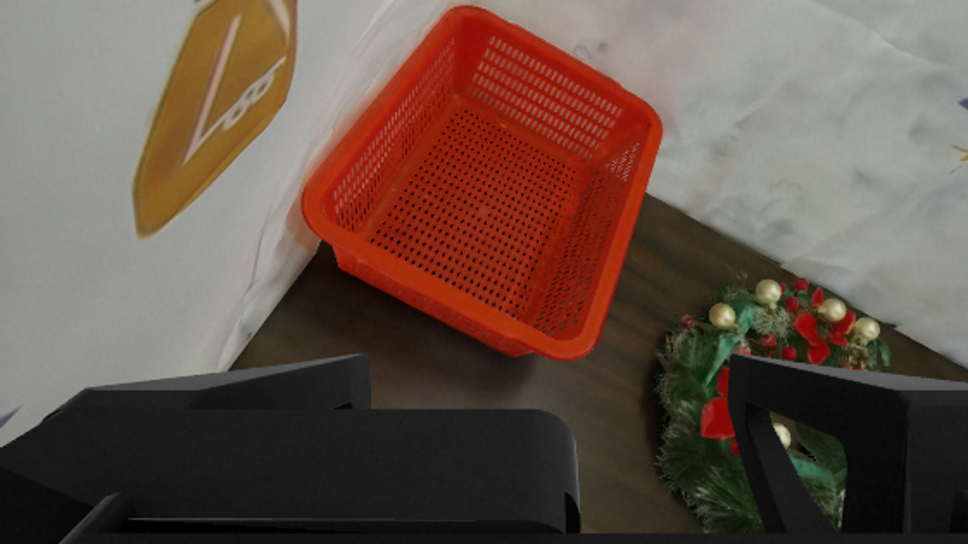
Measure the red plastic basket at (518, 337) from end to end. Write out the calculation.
True size ≈ 25.8 cm
Endpoints: (364, 112), (627, 250)
Size in pixels = √((627 − 364)² + (250 − 112)²) = 297 px
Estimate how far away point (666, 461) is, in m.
0.61
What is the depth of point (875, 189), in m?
0.73
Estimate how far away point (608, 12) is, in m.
0.69
